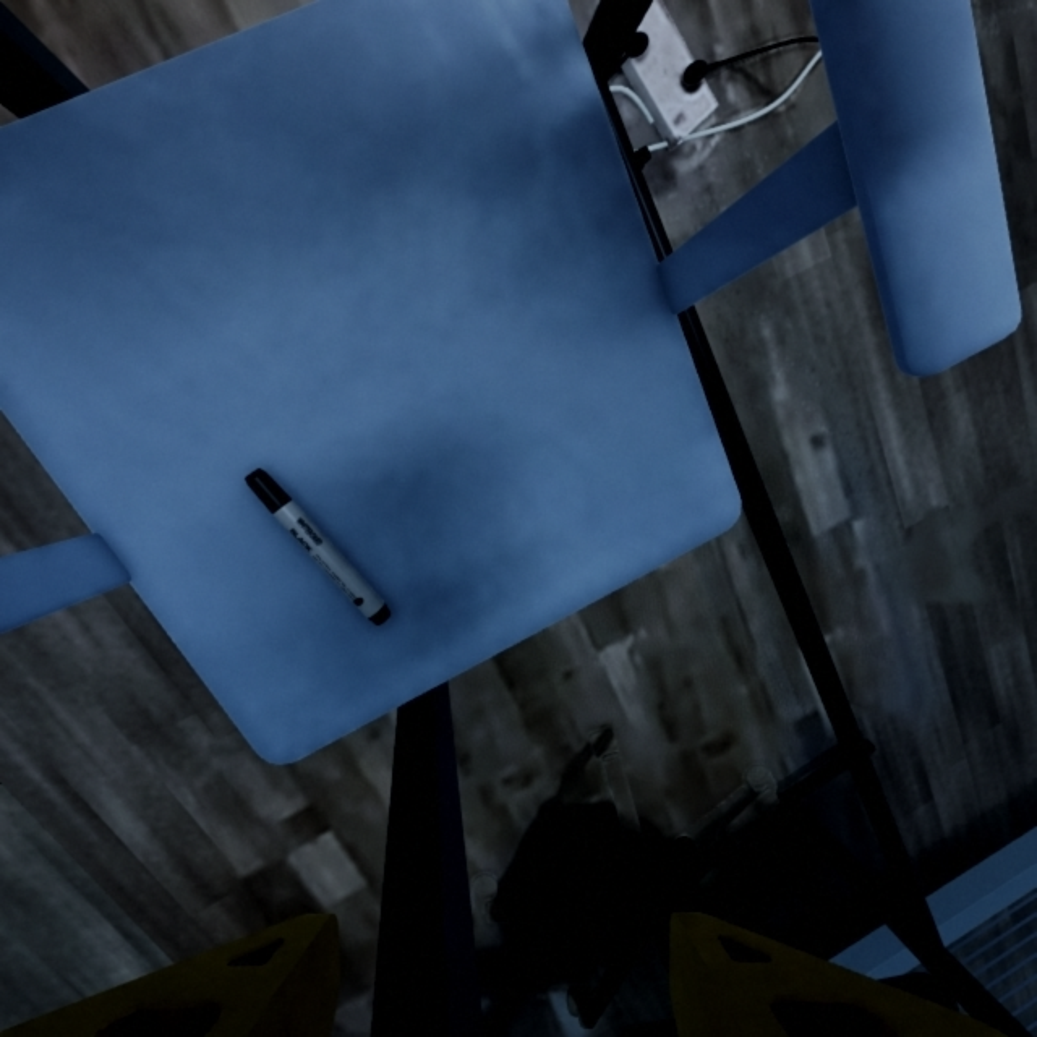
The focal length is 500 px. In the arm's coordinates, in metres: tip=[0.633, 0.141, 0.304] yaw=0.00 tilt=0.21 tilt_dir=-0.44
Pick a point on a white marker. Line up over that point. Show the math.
White marker: pixel (329, 566)
Going straight down, the gripper lands at: (437, 519)
Error right in the image ≈ -0.077 m
Error up in the image ≈ -0.028 m
Image right, in the arm's axes = (cos(yaw), sin(yaw)) = (cos(0.00), sin(0.00)) = (1.000, 0.000)
Image up, in the arm's axes = (-sin(yaw), cos(yaw)) = (0.000, 1.000)
Move = error right × image right + error up × image up = -0.077 × (1.000, 0.000) + (-0.028) × (0.000, 1.000) = (-0.077, -0.028) m
New position = tip + move = (0.633, 0.141) + (-0.077, -0.028) = (0.556, 0.113) m
Distance to move = √((-0.077)² + (-0.028)²) = 0.082 m
Already lined up (within 0.02 m)? 0.082 ≥ 0.02, so no
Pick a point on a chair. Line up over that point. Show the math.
Chair: pixel (417, 323)
Going straight down, the gripper lands at: (437, 519)
Error right in the image ≈ -0.009 m
Error up in the image ≈ 0.142 m
Image right, in the arm's axes = (cos(yaw), sin(yaw)) = (cos(0.00), sin(0.00)) = (1.000, 0.000)
Image up, in the arm's axes = (-sin(yaw), cos(yaw)) = (0.000, 1.000)
Move = error right × image right + error up × image up = -0.009 × (1.000, 0.000) + 0.142 × (0.000, 1.000) = (-0.009, 0.142) m
New position = tip + move = (0.633, 0.141) + (-0.009, 0.142) = (0.624, 0.283) m
Distance to move = √((-0.009)² + 0.142²) = 0.142 m
Already lined up (within 0.02 m)? 0.142 ≥ 0.02, so no
